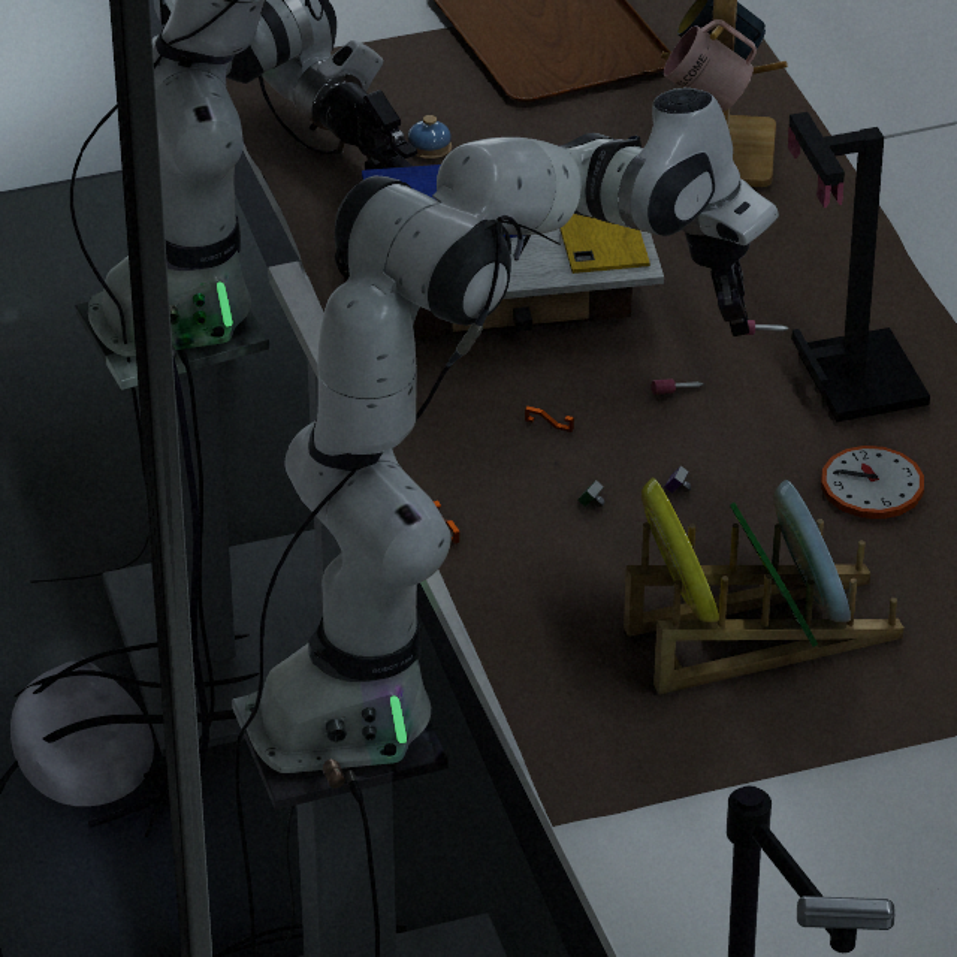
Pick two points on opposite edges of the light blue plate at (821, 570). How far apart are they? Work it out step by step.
True size ≈ 17.7 cm
Opposite edges: (777, 487), (844, 622)
Size in pixels = √((844 - 777)² + (622 - 487)²) = 151 px
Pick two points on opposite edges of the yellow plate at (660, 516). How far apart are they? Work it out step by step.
True size ≈ 17.5 cm
Opposite edges: (646, 484), (709, 621)
Size in pixels = √((709 - 646)² + (621 - 484)²) = 151 px
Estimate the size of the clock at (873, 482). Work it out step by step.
True size ≈ 12.9 cm
Opposite edges: (821, 482), (923, 482)
Size in pixels = 923 - 821 = 102 px
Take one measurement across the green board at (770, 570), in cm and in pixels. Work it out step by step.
True size ≈ 19.7 cm
Opposite edges: (731, 504), (816, 645)
Size in pixels = √((816 - 731)² + (645 - 504)²) = 165 px
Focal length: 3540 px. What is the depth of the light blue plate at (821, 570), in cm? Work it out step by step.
Distance from the camera = focal length × true size / size in pixels = 3540 × 17.7 / 151 = 415.0 cm
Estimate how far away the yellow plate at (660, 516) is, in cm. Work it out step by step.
Distance from the camera = focal length × true size / size in pixels = 3540 × 17.5 / 151 = 410.3 cm
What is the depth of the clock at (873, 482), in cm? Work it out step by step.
Distance from the camera = focal length × true size / size in pixels = 3540 × 12.9 / 102 = 447.7 cm
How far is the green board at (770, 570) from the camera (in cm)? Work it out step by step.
Distance from the camera = focal length × true size / size in pixels = 3540 × 19.7 / 165 = 422.7 cm
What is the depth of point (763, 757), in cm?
410.2
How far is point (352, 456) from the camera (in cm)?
403.2
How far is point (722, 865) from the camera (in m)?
3.98
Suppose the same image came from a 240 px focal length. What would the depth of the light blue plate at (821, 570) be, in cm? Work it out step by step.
Distance from the camera = focal length × true size / size in pixels = 240 × 17.7 / 151 = 28.1 cm
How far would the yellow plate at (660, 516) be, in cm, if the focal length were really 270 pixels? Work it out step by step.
Distance from the camera = focal length × true size / size in pixels = 270 × 17.5 / 151 = 31.3 cm
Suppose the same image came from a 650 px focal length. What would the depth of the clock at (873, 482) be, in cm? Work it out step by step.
Distance from the camera = focal length × true size / size in pixels = 650 × 12.9 / 102 = 82.2 cm
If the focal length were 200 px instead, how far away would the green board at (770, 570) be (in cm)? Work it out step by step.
Distance from the camera = focal length × true size / size in pixels = 200 × 19.7 / 165 = 23.9 cm
